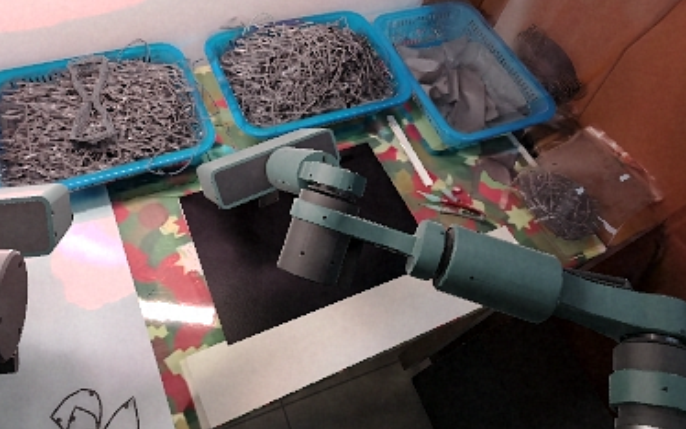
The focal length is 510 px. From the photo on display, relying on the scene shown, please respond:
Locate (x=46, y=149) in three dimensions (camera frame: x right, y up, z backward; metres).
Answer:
(-0.363, 0.079, -0.594)

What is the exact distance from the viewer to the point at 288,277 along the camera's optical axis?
0.66 meters

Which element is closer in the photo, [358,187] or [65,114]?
[358,187]

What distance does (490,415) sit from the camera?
1.09m

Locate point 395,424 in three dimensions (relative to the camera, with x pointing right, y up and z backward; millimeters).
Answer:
(121, -509, -1342)

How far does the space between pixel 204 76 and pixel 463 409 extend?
0.89m

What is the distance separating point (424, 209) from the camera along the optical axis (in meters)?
0.76

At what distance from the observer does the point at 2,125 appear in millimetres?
629

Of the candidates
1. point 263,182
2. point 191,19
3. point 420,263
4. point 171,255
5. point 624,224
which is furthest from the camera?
point 624,224

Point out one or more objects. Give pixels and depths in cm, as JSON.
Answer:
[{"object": "blue basket", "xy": [543, 101], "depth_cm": 83.7}]

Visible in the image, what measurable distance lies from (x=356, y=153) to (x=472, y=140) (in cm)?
16.8

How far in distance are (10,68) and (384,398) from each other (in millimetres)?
1117

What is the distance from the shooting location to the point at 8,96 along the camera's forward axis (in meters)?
0.65

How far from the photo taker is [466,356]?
110.6 cm

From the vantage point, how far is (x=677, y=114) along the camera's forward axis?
29.58 inches

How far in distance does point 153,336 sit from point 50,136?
280mm

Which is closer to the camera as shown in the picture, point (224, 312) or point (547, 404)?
point (224, 312)

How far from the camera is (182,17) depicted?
0.71 meters
